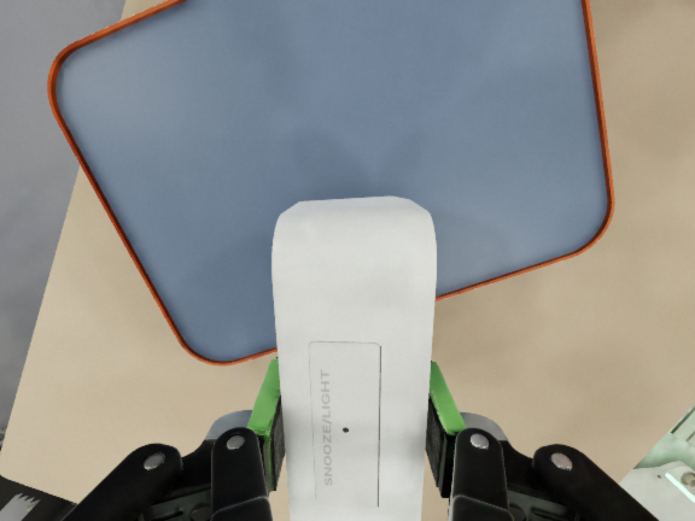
Out of the white digital clock at (334, 247) and the spot at (124, 280), which one is the farther away?
A) the spot at (124, 280) B) the white digital clock at (334, 247)

A

I need the actual distance from the white digital clock at (334, 247) to the spot at (669, 328), not the on-screen one.
A) 0.370 m B) 1.523 m C) 3.090 m D) 0.750 m

A

The spot at (638, 520) nearer to the lens than the spot at (140, 372)?
A) Yes B) No

A

Give me the range from the camera to the spot at (513, 390).
A) 0.525 m B) 0.842 m C) 0.327 m D) 1.350 m

C

So how far away from us is the spot at (603, 256) in this picture?
A) 0.168 m B) 0.290 m

B

In this picture, how far from the camera is the spot at (669, 328)?
A) 0.310 m B) 0.563 m C) 0.170 m

A

